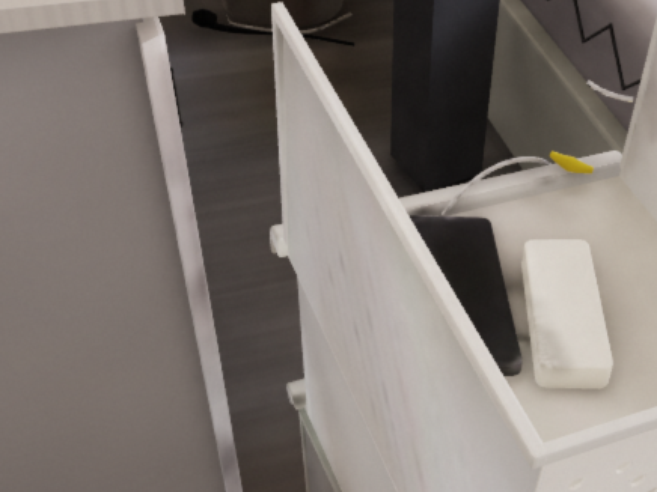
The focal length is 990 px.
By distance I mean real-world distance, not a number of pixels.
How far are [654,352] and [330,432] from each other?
30.8 centimetres

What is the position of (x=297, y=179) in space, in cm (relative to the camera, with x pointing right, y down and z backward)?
(-2.1, -4.7, -75.1)

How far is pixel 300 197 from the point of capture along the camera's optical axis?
29.66 inches

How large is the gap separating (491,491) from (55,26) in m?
0.395

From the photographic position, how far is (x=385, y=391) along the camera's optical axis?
0.638 metres

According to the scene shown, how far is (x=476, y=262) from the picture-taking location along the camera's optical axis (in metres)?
0.807

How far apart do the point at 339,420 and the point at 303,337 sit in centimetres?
9.4

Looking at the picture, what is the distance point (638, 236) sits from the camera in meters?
0.843

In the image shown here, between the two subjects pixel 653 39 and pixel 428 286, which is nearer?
pixel 428 286

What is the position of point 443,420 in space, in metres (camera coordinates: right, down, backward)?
(0.062, 0.096, -0.536)

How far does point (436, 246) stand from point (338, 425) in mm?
178

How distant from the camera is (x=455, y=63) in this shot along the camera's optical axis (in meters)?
1.515

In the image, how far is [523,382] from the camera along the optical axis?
72.3 centimetres

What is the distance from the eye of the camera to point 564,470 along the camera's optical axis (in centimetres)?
42.7

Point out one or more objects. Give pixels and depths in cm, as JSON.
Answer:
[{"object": "white power bank", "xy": [562, 315], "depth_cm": 74.0}, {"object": "white cabinet door", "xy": [157, 69], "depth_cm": 70.6}]

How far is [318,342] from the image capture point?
84.9cm
